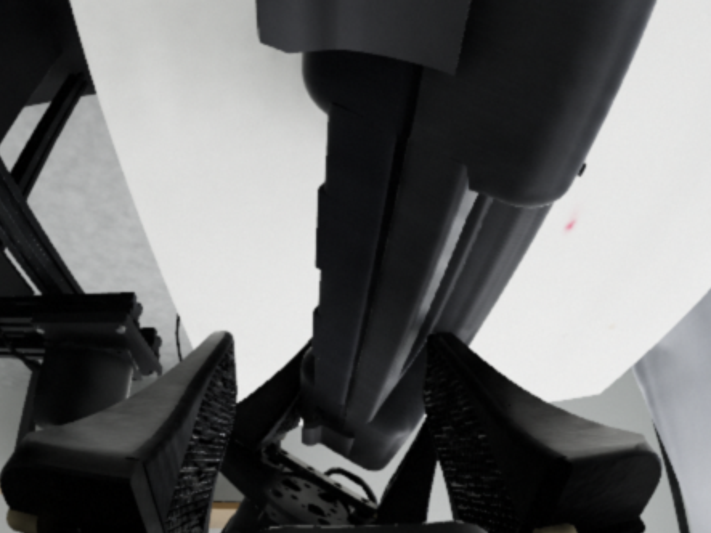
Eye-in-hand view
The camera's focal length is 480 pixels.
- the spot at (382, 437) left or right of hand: right
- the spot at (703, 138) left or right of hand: right
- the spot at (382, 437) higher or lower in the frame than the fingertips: lower
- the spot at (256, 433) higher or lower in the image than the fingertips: lower
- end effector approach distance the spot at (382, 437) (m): 0.027
